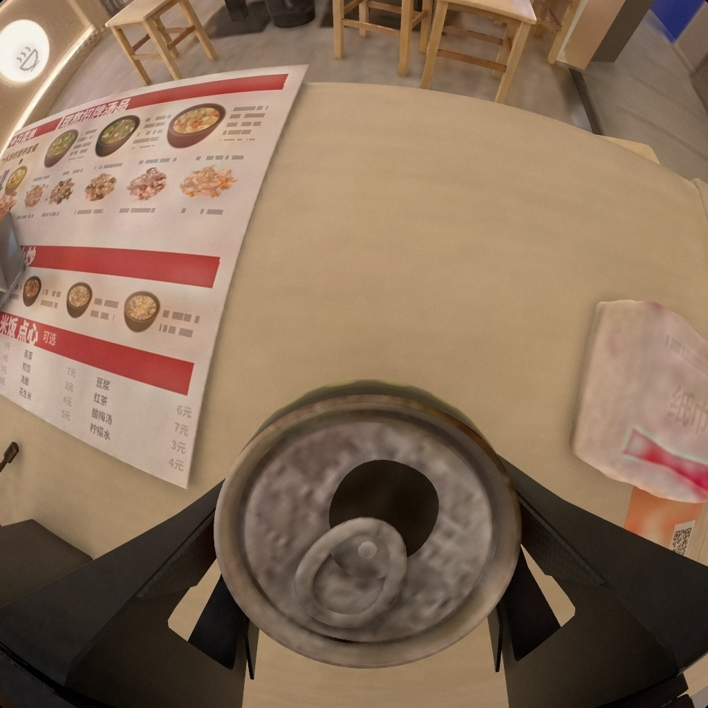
What depth would a depth sensor at the camera report for the can seen at (321, 522)?
Answer: 5.6 cm.
Which is closer to the camera if you compare the stool seen at (552, 24) and the menu sheet seen at (140, 321)?
Answer: The menu sheet.
Compare the depth of the surface at (392, 32) and the surface at (272, 106); which is closer to the camera?
Answer: The surface at (272, 106).
between the surface at (265, 510) and the surface at (442, 81) which is further from camera
Answer: The surface at (442, 81).
So how far away from us is the surface at (76, 260) in this picture?
Answer: 18.7 cm.
What distance separates the surface at (373, 14) from the camera?
Answer: 110.9 cm.
